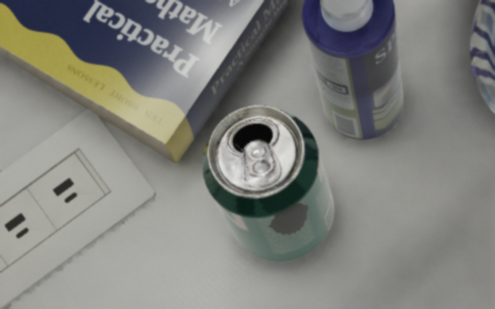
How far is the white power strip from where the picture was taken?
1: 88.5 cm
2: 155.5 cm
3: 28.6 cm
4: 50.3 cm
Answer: 1: 88.5 cm
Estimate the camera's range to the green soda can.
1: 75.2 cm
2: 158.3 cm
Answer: 1: 75.2 cm
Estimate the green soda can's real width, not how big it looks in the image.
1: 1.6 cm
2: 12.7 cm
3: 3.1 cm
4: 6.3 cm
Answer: 4: 6.3 cm
